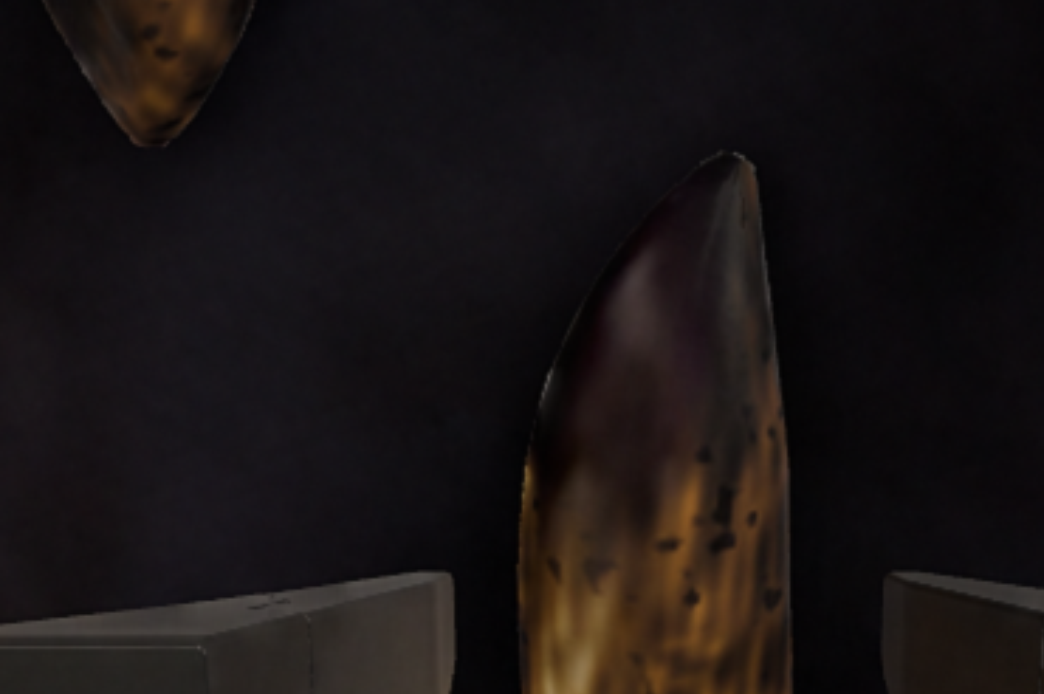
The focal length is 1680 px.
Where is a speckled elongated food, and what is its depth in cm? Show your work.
Pixel: (687, 289)
Edges: (519, 531), (786, 525)
Apparent span = √((786 − 519)² + (531 − 525)²) = 267 px
Physical span ≈ 2.9 cm
Distance = focal length × physical span ÷ apparent span = 1680 × 2.9 ÷ 267 = 18.2 cm
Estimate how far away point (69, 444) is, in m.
0.20
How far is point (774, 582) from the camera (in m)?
0.18
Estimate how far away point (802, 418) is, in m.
0.20
